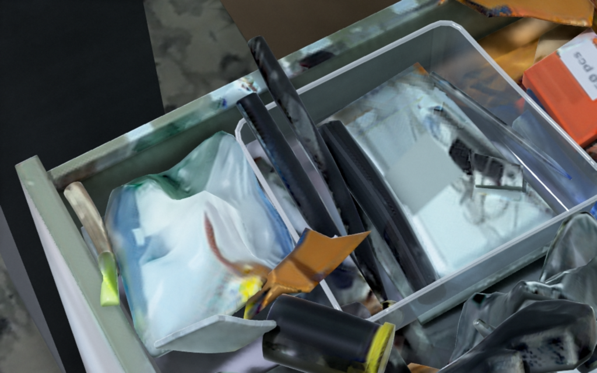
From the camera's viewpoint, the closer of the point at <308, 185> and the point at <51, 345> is the point at <308, 185>.
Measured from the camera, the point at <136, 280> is 106.5 centimeters away.
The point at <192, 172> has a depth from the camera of 113.9 centimeters.
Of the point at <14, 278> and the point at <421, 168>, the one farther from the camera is the point at <14, 278>.
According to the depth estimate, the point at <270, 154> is 112.6 centimeters from the camera.
